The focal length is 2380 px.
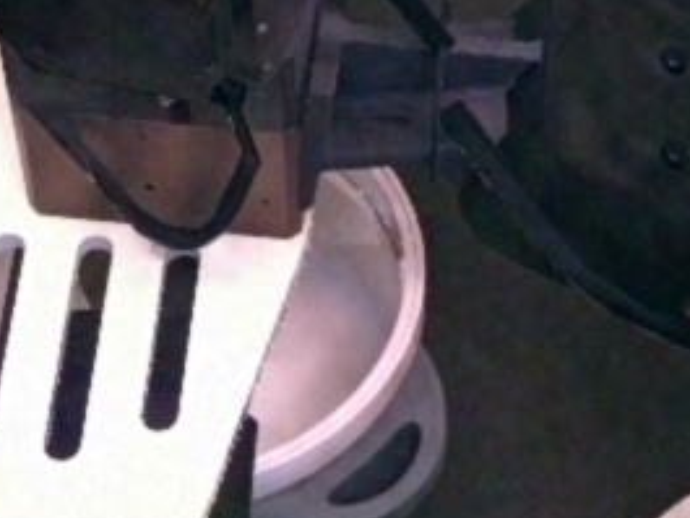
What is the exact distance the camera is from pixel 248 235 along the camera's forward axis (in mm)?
402

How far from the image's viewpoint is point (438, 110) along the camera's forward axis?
0.371 m

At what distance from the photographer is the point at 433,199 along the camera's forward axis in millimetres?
617

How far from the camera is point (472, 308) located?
1.954 ft

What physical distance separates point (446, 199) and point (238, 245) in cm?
22.0

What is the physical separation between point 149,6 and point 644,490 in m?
0.263

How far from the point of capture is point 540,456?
56.9 cm

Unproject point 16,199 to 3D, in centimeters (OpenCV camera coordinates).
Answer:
(-5.6, -1.0, 40.8)

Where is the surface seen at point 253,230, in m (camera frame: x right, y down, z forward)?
(-0.015, -0.005, 0.401)

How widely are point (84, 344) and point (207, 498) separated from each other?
0.041m

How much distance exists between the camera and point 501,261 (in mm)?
604

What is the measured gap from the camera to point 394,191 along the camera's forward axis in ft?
1.790

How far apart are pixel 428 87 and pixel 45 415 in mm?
81

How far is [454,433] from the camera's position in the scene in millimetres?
574

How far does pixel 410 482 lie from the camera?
50.9cm

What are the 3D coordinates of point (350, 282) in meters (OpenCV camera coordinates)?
(0.001, 0.006, 0.591)
